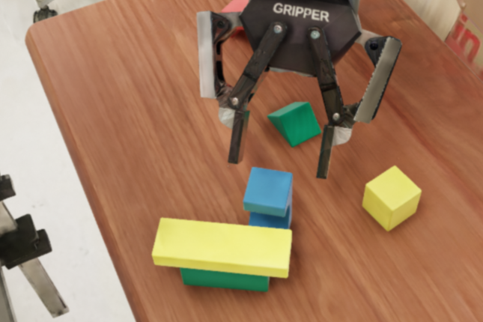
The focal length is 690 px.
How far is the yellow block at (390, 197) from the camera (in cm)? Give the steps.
Real size ≈ 4.0 cm
Edge pixels: (372, 216), (409, 179)
Size in pixels = √((409 − 372)² + (216 − 179)²) = 52 px
Depth = focal length × real size / size in pixels = 690 × 4.0 / 52 = 53.1 cm
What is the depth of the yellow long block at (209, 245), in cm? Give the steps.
Real size ≈ 9.0 cm
Edge pixels: (155, 240), (289, 253)
Size in pixels = √((289 − 155)² + (253 − 240)²) = 135 px
Depth = focal length × real size / size in pixels = 690 × 9.0 / 135 = 46.0 cm
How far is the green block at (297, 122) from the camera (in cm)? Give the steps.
Real size ≈ 3.2 cm
Edge pixels: (279, 131), (314, 114)
Size in pixels = √((314 − 279)² + (131 − 114)²) = 39 px
Depth = focal length × real size / size in pixels = 690 × 3.2 / 39 = 56.6 cm
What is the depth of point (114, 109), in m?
0.586
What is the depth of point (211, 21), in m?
0.466
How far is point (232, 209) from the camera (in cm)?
52.1
